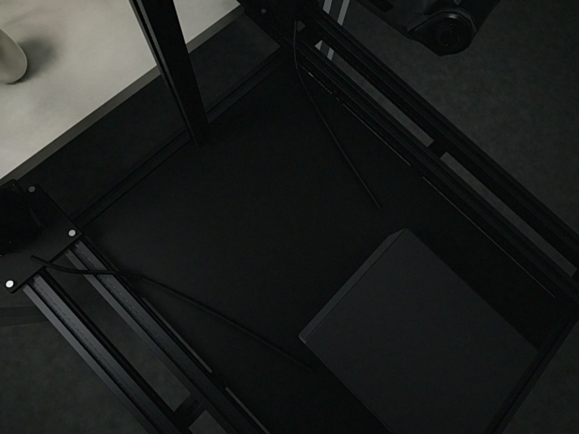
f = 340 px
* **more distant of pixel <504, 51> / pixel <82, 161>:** pixel <504, 51>
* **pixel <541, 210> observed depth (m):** 0.59
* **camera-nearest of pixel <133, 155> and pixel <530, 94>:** pixel <133, 155>
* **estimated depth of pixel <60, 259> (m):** 1.21
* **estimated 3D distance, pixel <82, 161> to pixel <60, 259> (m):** 0.38
